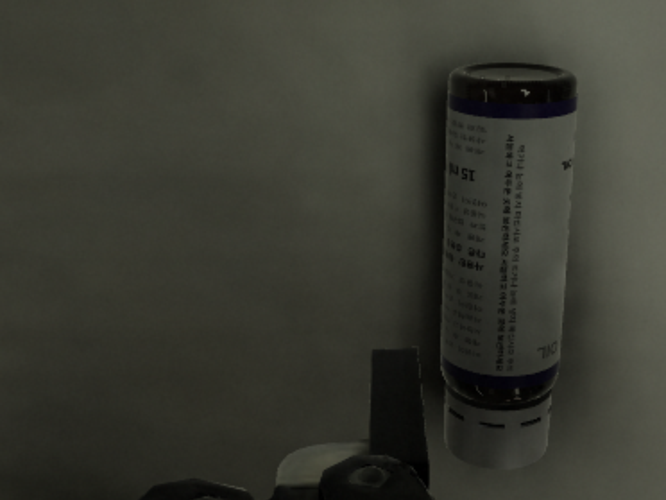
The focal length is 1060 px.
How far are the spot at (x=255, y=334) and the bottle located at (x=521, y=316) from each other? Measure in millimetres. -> About 60 mm.
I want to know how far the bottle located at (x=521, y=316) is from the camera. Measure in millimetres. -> About 197 mm.
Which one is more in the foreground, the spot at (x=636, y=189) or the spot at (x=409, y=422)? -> The spot at (x=409, y=422).
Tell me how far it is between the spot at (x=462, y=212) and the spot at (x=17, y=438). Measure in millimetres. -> About 112 mm.
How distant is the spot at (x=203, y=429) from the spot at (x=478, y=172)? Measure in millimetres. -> About 88 mm.
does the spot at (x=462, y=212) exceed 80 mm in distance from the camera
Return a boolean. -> True
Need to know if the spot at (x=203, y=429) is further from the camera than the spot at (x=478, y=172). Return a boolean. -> True
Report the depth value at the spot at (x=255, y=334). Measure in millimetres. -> About 226 mm.
